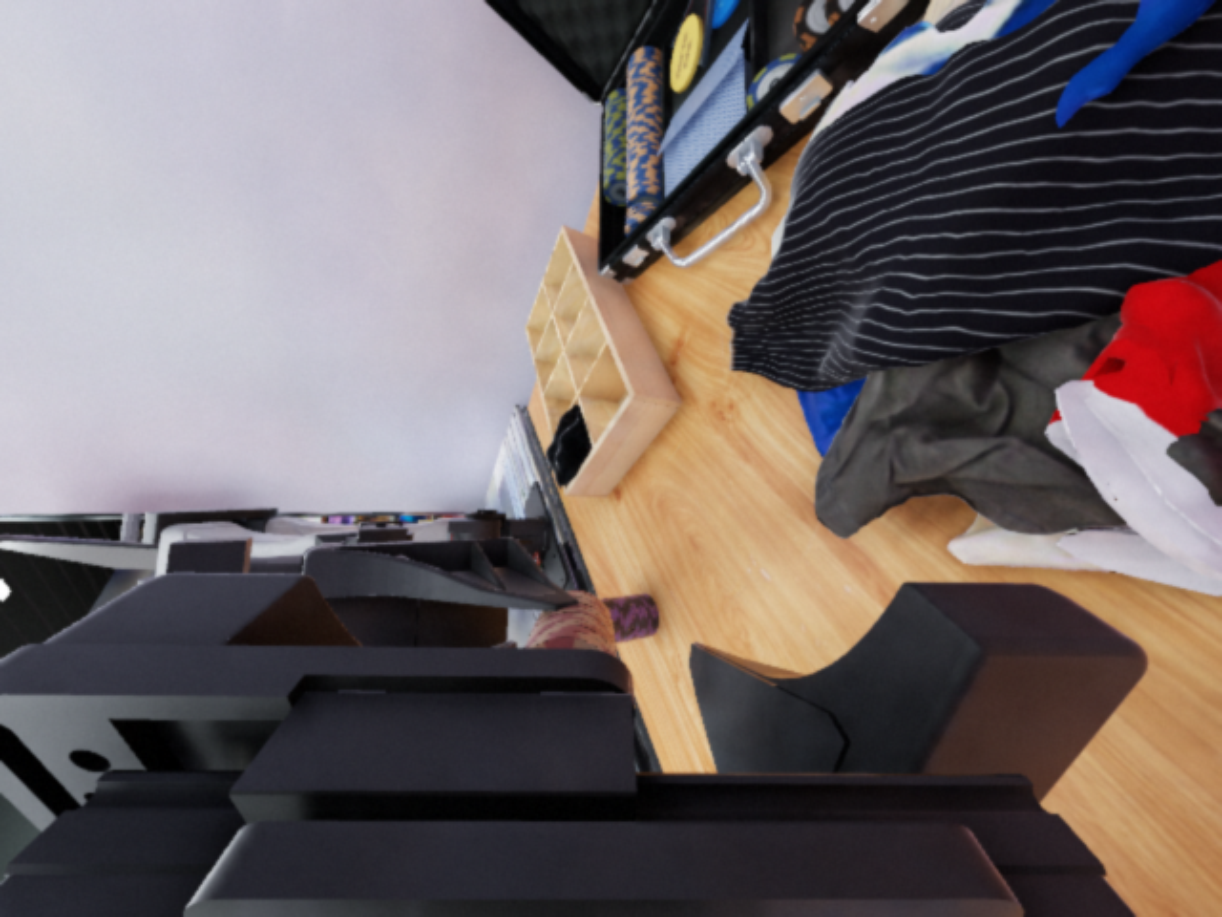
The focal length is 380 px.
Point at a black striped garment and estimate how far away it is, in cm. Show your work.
Location: (923, 203)
Edges: (945, 65), (1015, 341)
Size in pixels = √((1015 - 945)² + (341 - 65)²) = 285 px
Physical size ≈ 9.7 cm
Distance = focal length × physical size / size in pixels = 380 × 9.7 / 285 = 12.9 cm
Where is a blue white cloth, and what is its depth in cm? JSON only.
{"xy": [917, 54], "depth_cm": 13.8}
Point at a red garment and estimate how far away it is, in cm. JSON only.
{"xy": [1127, 455], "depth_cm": 10.8}
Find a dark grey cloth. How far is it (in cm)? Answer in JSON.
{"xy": [995, 415], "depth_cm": 13.4}
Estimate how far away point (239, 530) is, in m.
0.393
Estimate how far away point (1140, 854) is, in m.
0.131
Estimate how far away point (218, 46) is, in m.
0.393
